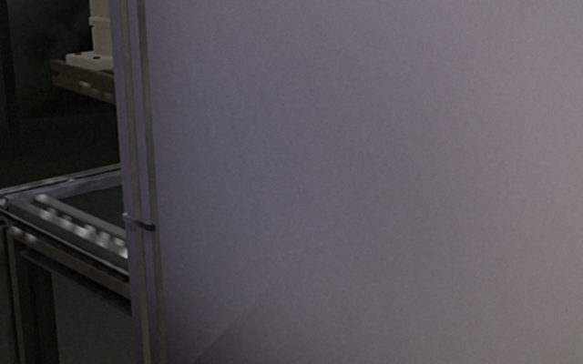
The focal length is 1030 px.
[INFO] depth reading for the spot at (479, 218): 408 mm
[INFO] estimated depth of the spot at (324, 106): 467 mm
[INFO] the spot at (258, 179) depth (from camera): 518 mm
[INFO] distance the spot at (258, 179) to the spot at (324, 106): 69 mm
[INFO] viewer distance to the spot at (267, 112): 501 mm
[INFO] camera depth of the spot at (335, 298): 489 mm
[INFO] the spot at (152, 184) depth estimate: 600 mm
